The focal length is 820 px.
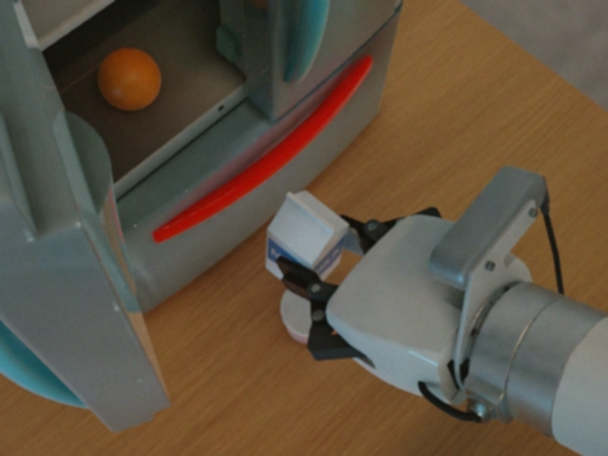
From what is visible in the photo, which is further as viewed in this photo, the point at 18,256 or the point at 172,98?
the point at 172,98

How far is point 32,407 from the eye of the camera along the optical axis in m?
0.80

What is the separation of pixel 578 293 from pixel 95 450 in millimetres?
513

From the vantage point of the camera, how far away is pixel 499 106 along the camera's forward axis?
0.96m

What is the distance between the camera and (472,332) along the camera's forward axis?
47.8 centimetres

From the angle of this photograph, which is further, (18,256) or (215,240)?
(215,240)

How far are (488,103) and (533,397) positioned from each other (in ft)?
1.88

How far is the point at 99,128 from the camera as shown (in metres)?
0.68

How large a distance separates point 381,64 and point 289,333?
0.941 ft

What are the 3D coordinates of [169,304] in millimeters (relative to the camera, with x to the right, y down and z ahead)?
(-138, 79, 846)

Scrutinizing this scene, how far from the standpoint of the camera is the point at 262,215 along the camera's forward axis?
2.782ft

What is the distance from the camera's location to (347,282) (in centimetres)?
54.3

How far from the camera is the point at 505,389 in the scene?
46.0 centimetres

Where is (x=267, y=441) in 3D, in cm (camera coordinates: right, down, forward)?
(-3.5, 20.5, 79.2)

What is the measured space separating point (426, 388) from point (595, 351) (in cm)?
10.4

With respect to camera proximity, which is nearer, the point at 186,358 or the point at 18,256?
the point at 18,256

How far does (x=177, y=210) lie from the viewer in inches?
27.16
